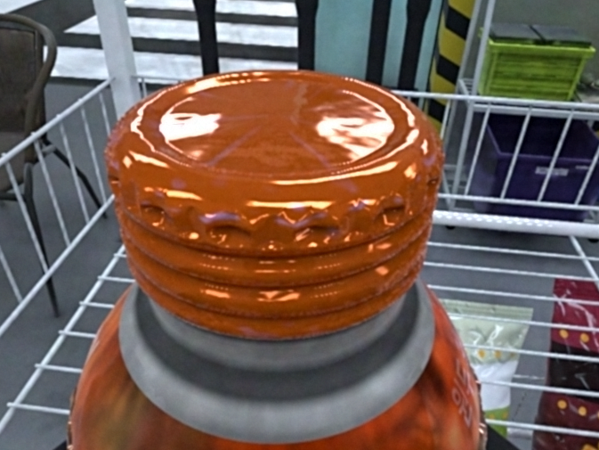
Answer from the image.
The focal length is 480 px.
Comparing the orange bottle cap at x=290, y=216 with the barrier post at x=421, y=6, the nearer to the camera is the orange bottle cap.
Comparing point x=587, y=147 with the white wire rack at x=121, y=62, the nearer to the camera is the white wire rack at x=121, y=62.
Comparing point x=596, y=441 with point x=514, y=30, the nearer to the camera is point x=596, y=441.
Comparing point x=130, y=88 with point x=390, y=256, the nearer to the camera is point x=390, y=256.
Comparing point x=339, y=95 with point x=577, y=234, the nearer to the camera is point x=339, y=95.
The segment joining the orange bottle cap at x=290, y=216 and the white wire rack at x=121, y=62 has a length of 32.8 centimeters.
